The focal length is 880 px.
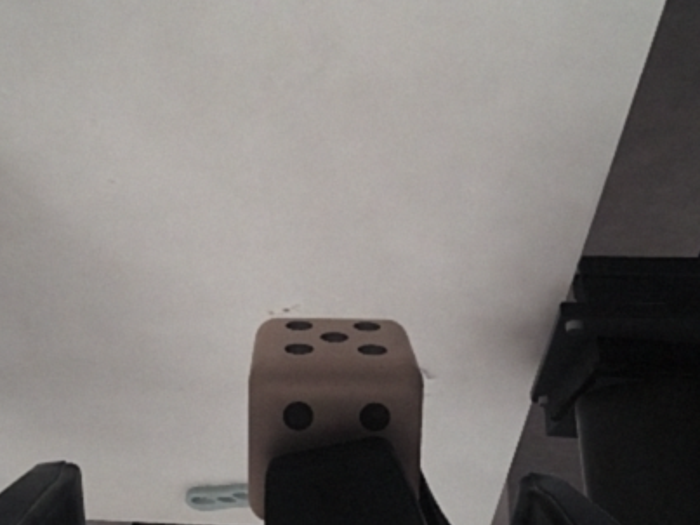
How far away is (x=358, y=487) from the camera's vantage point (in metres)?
0.145

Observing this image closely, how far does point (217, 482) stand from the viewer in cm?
80.9

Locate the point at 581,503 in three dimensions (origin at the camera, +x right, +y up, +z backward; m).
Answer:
(0.027, -0.028, -0.107)

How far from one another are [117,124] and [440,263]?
168 millimetres

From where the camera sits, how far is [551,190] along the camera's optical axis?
1.190 feet

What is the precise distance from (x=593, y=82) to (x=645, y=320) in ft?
0.533

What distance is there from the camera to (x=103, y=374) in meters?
0.578

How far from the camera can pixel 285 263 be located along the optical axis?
42.9 cm

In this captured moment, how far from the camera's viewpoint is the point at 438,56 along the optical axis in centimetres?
29.4

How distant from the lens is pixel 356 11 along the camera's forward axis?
276 mm

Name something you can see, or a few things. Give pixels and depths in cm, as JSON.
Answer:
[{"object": "die", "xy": [304, 360], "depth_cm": 15.0}, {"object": "curved grey-blue slab", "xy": [238, 499], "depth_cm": 82.9}]

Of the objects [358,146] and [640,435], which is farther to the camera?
[640,435]

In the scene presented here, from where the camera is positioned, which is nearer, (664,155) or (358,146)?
(358,146)

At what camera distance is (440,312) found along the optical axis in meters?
0.470

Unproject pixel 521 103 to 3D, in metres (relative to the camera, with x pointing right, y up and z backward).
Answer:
(0.061, 0.057, -0.314)

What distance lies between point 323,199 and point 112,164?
9.0cm

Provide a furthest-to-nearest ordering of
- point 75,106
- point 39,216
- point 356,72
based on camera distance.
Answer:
point 39,216, point 75,106, point 356,72

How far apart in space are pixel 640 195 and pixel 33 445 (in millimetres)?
1318
